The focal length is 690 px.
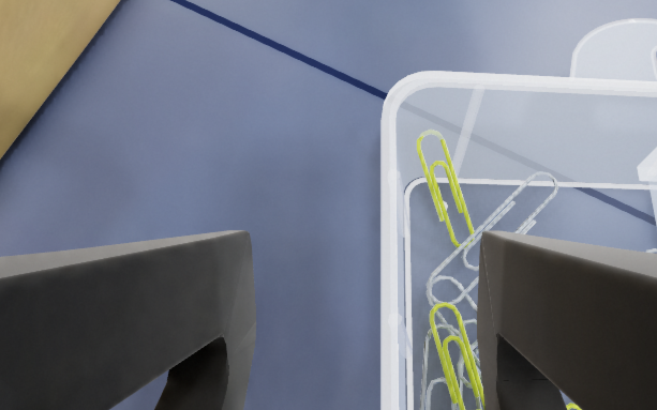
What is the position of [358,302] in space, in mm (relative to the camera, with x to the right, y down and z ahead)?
(7, 23, 167)

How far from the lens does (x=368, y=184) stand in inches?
7.01

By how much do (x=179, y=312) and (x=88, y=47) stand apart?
5.94 inches

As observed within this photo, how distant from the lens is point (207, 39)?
19.3cm

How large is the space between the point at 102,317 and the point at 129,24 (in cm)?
16.4

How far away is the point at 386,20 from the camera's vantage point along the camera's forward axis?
0.647 ft

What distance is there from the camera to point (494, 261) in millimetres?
71

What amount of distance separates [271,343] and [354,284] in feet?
0.08

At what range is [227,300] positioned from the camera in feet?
0.24

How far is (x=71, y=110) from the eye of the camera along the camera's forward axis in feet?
0.60

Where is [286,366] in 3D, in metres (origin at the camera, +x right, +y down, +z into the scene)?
(-0.009, 0.036, 0.161)

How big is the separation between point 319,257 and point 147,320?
12.0cm

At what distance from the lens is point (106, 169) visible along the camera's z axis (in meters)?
0.18

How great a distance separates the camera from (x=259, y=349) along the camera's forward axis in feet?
0.53

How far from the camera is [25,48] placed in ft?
0.54

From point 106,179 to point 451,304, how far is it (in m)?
0.09

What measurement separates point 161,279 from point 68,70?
0.482ft

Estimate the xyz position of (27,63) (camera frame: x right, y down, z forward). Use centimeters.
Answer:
(-7.0, -3.3, 16.6)
